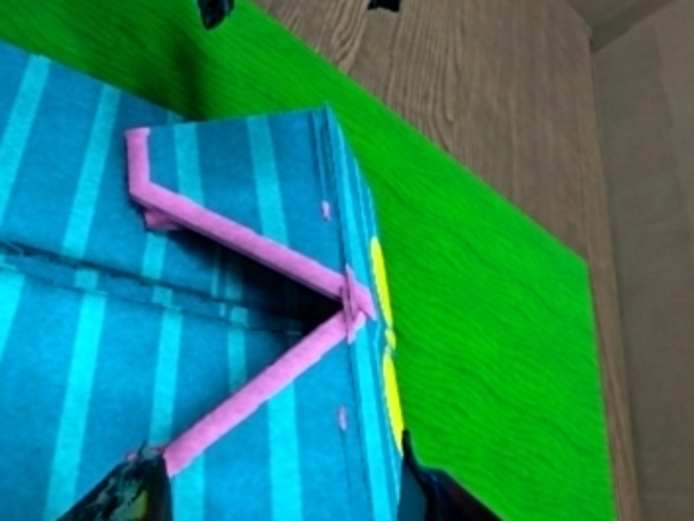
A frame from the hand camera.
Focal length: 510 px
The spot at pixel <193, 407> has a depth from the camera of 6.2 inches.
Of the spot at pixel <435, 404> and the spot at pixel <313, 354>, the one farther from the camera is the spot at pixel <435, 404>.
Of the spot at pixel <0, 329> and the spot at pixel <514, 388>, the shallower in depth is the spot at pixel <0, 329>.
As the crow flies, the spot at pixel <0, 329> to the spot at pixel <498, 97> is 22.6 inches.
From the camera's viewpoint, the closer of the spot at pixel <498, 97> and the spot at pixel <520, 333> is the spot at pixel <520, 333>.
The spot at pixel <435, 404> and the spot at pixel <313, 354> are 4.4 inches apart.
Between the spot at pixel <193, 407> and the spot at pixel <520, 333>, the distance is 8.4 inches.
